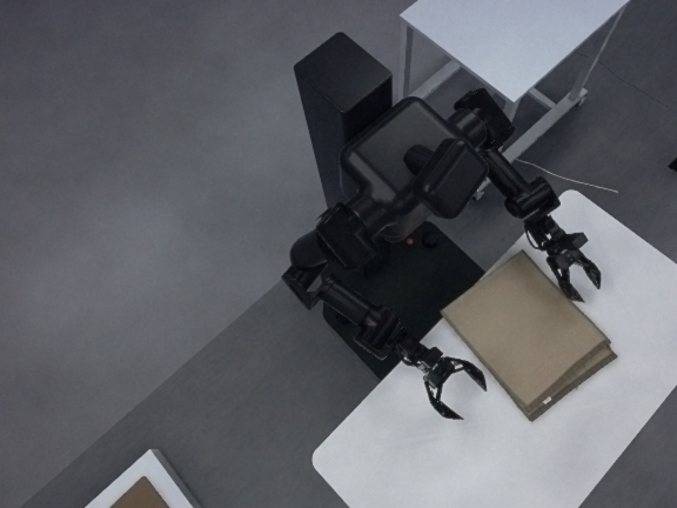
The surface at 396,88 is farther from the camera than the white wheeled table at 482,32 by 0.83 m.
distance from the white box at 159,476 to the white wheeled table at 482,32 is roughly 2.16 m
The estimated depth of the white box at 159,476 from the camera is 2.21 m.
